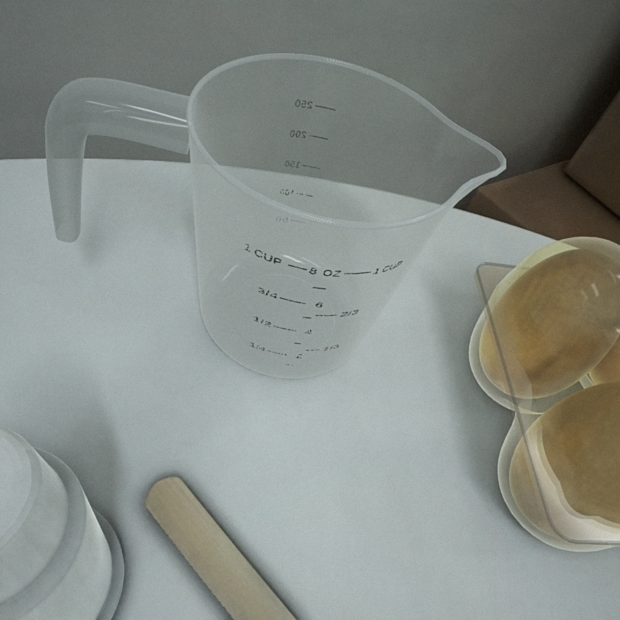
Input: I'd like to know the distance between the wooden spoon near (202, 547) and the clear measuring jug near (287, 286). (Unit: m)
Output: 0.079
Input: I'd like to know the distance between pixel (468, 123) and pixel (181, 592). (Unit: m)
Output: 0.640
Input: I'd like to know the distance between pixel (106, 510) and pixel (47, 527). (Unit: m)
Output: 0.066
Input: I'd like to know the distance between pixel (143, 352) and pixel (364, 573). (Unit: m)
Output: 0.105
